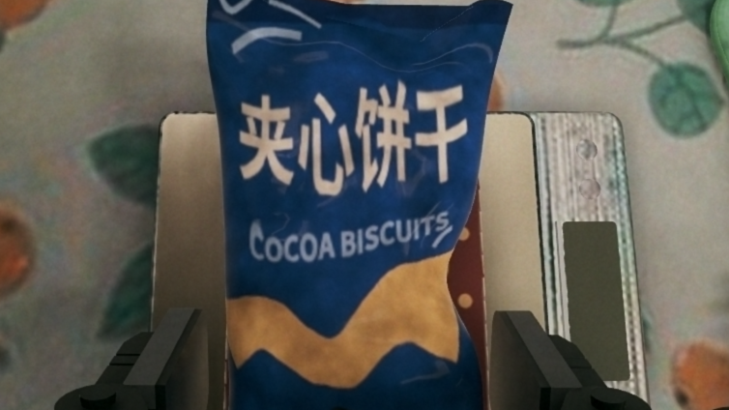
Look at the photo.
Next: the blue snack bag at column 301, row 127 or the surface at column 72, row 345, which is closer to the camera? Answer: blue snack bag at column 301, row 127
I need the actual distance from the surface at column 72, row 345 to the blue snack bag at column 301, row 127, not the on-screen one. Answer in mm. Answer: 97
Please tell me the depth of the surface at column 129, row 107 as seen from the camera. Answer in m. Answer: 0.217
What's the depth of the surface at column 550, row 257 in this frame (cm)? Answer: 20.4
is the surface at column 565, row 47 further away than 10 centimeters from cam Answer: Yes.
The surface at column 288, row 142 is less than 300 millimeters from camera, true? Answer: Yes.
